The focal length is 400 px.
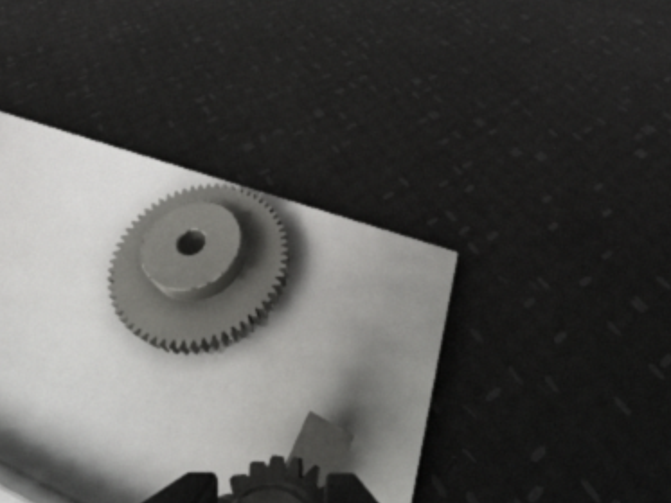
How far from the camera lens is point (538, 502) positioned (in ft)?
0.437

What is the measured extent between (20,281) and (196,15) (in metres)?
0.183

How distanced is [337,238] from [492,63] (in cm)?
14.7

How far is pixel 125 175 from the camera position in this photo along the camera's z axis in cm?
17.1

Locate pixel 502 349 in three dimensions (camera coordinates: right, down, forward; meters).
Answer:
(0.059, 0.030, 0.150)

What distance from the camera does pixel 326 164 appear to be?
183mm

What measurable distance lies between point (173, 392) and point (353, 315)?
62mm

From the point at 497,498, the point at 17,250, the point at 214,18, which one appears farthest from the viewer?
the point at 214,18

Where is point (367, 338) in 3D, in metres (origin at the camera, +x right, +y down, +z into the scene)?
(0.011, 0.026, 0.144)

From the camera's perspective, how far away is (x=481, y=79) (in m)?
0.208

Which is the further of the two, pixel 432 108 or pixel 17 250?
pixel 432 108

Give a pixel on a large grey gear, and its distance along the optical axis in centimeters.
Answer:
(214,234), 13.6 centimeters

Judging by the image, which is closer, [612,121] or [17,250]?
[17,250]

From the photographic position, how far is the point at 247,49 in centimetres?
21.8

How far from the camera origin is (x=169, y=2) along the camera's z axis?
0.235m

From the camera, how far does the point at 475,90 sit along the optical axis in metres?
0.204

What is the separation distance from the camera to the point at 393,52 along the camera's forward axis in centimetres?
21.6

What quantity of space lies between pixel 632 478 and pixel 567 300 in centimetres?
5.4
